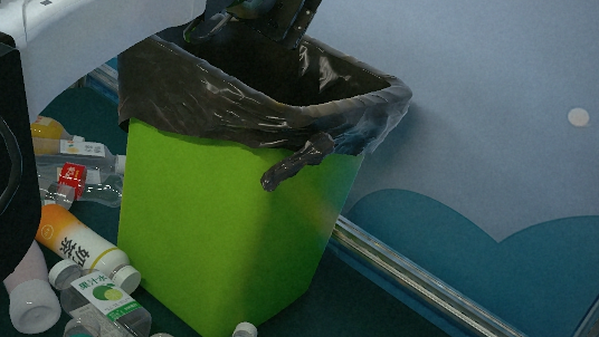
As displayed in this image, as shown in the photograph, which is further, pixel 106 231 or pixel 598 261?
pixel 106 231

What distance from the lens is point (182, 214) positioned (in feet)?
2.532

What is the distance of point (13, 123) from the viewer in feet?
0.894

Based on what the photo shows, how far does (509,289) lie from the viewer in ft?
2.938

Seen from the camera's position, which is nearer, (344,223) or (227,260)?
(227,260)

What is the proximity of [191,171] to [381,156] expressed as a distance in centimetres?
36.1

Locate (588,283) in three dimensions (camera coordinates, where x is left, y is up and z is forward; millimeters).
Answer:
(-400, -160, 820)

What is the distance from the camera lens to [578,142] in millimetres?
803

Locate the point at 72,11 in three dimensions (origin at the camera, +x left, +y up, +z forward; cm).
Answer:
(11.6, 8.0, 30.9)

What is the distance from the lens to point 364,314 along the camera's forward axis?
0.953 m

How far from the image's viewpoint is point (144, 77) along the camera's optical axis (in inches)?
28.48

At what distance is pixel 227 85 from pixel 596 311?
0.591m

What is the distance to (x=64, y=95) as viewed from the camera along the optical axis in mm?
1343

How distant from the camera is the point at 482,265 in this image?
915 mm

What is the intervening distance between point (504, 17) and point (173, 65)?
18.13 inches

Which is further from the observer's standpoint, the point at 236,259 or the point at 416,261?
the point at 416,261

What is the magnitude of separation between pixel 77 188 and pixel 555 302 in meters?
0.754
